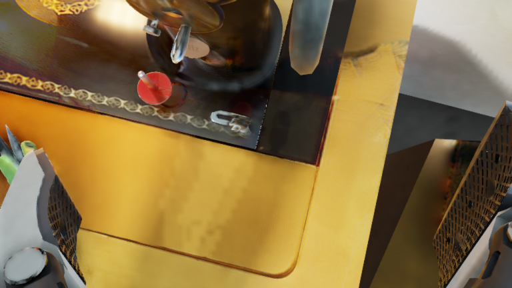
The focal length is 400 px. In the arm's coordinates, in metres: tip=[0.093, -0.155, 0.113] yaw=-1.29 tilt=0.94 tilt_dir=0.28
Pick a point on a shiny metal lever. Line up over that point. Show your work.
Shiny metal lever: pixel (180, 39)
Where the gripper would land: (262, 164)
Error right in the picture ~ -0.044 m
Error up in the picture ~ 0.065 m
Picture right, in the arm's axes = (cos(yaw), sin(yaw)) = (cos(-1.29), sin(-1.29)) = (0.277, -0.961)
Picture up, in the arm's axes = (-sin(yaw), cos(yaw)) = (0.961, 0.277)
Move = error right * picture right + error up * picture up = -0.044 * (0.277, -0.961) + 0.065 * (0.961, 0.277) = (0.050, 0.060) m
Target = tip + move = (0.093, -0.155) + (0.050, 0.060) = (0.143, -0.095) m
Length of the move = sqrt(0.050**2 + 0.060**2) = 0.078 m
Already lined up (within 0.02 m)? 0.078 >= 0.02, so no
